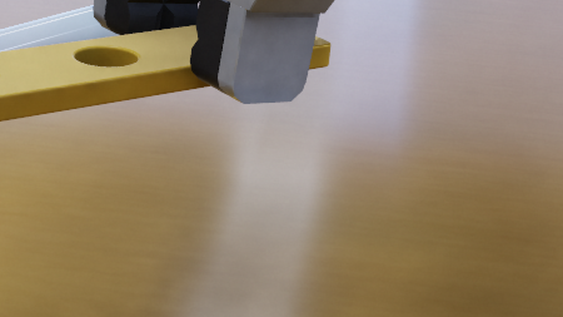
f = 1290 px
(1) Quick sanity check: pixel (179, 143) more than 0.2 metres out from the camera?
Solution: yes
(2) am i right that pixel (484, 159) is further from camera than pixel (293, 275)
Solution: yes
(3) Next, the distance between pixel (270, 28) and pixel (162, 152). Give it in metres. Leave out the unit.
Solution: 0.175
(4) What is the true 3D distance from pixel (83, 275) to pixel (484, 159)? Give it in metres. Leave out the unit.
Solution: 0.152
